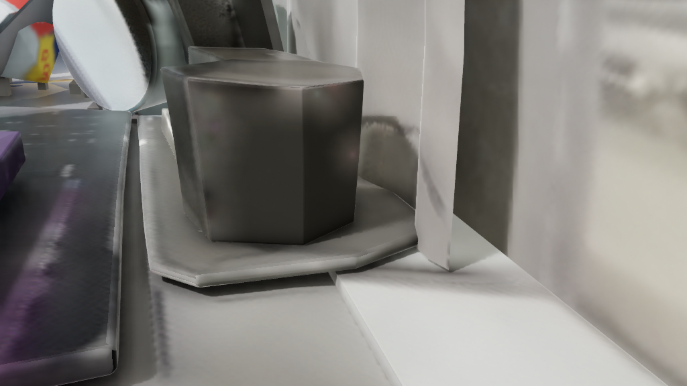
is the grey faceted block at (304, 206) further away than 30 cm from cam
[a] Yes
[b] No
b
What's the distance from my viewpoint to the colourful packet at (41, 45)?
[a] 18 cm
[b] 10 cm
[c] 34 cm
c
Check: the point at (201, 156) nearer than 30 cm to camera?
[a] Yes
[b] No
a
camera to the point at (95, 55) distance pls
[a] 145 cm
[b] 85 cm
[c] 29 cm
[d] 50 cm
c
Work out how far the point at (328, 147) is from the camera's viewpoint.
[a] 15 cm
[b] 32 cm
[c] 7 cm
a
